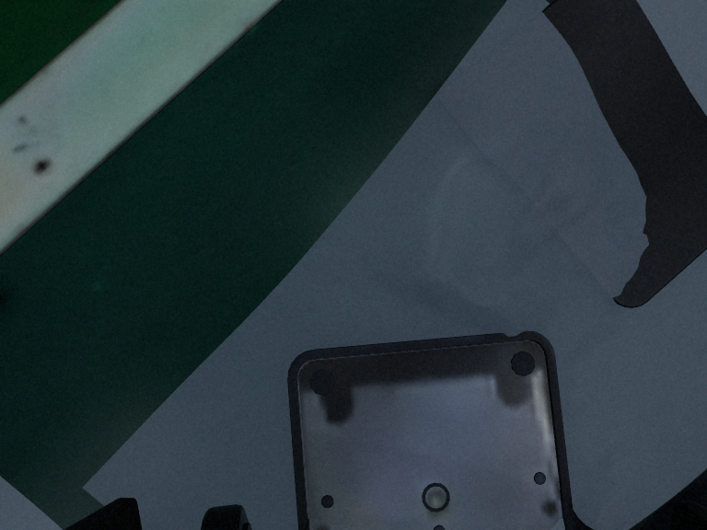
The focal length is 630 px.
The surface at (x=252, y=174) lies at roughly 30.7 cm from the camera.
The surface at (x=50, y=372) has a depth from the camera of 29.0 cm.
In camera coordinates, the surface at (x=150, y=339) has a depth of 29.5 cm.
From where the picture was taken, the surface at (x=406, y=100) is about 31.7 cm away.
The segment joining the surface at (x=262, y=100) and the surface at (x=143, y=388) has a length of 14.9 cm.
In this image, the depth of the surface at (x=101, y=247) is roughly 29.8 cm.
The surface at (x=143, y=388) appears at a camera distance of 29.3 cm.
